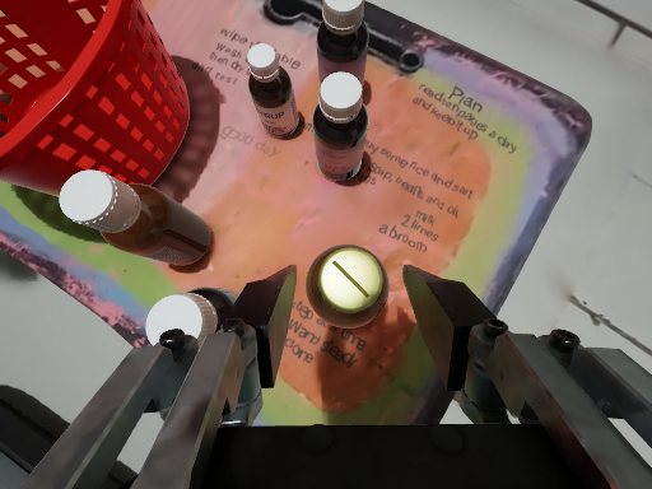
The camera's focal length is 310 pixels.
is the amber bottle white cap located at 161,238 more distant from the lens than pixel 274,321
(A) No (B) Yes
=> (B) Yes
Distance to pixel 178,22 exceeds distance to pixel 110,41 by how much?
(A) 0.15 m (B) 0.26 m
=> (A) 0.15 m
Are the camera and pixel 443,333 separated by more than 0.05 m?
(A) Yes (B) No
=> (A) Yes
how far away is pixel 242,5 from the camera in this shot
(A) 0.19 m (B) 0.33 m
=> (B) 0.33 m
